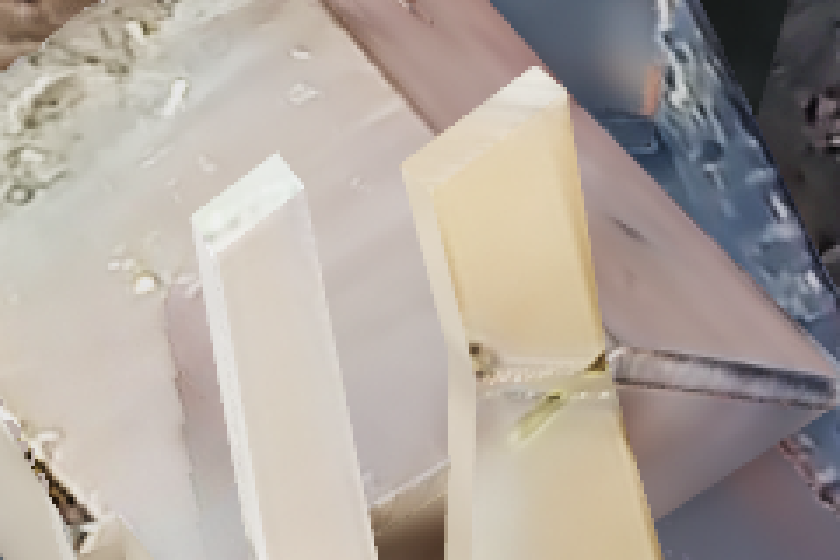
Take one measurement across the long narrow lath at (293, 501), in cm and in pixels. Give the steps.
True size ≈ 3.5 cm
Edge pixels: (241, 514), (363, 484)
Size in the image = √((363 − 241)² + (514 − 484)²) = 126 px
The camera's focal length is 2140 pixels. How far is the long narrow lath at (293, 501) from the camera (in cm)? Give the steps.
Depth = focal length × true size / size in the image = 2140 × 3.5 / 126 = 59.4 cm
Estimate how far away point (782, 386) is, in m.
0.827
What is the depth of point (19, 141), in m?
0.727
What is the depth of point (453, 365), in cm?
64.9
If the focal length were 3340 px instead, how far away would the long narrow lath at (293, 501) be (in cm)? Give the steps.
Depth = focal length × true size / size in the image = 3340 × 3.5 / 126 = 92.8 cm
